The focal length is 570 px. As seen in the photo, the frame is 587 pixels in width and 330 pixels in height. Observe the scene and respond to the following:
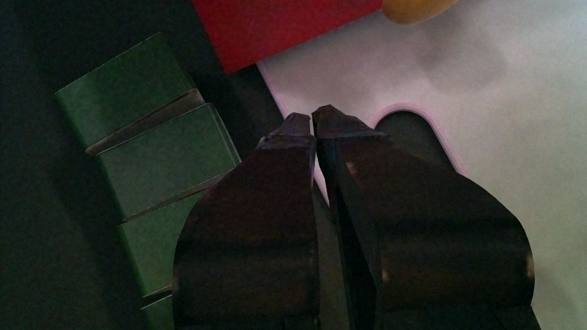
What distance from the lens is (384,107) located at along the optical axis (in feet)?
0.644

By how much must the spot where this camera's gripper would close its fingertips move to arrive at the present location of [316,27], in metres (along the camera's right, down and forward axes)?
(0.003, -0.033, 0.037)

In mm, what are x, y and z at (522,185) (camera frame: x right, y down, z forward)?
(76, 7, 191)

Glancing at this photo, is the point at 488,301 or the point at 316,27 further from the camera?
the point at 316,27

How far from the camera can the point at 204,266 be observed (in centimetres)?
7.3

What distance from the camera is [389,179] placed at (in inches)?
3.79

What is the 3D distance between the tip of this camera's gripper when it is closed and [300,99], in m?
0.048

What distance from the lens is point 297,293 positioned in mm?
73

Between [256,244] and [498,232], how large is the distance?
3.2 cm

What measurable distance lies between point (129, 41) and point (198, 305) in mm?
156

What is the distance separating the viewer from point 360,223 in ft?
0.304

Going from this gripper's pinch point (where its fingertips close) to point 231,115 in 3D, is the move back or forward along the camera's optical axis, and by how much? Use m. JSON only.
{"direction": "forward", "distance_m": 0.052}

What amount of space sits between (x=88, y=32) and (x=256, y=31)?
2.96 inches

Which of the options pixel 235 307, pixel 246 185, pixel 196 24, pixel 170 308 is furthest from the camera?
pixel 196 24

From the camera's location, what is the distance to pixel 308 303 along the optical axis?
0.242 feet

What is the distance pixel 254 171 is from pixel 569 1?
153 mm

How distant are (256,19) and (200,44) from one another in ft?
0.169

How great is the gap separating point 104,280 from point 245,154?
0.211 ft

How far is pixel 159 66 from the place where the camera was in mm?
167

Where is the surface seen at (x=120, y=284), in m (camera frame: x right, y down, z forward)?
(-0.059, 0.041, 0.195)

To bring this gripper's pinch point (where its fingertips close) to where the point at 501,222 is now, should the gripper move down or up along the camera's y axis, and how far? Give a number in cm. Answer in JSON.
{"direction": "down", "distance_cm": 1.9}

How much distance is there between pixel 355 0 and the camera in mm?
179

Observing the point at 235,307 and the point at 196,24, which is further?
the point at 196,24

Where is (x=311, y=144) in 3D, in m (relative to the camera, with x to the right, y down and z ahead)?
(0.004, -0.004, 0.122)

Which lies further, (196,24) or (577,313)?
(196,24)

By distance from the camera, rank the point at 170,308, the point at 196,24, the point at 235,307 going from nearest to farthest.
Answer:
the point at 235,307, the point at 170,308, the point at 196,24

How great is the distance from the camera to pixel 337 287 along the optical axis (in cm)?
19.3
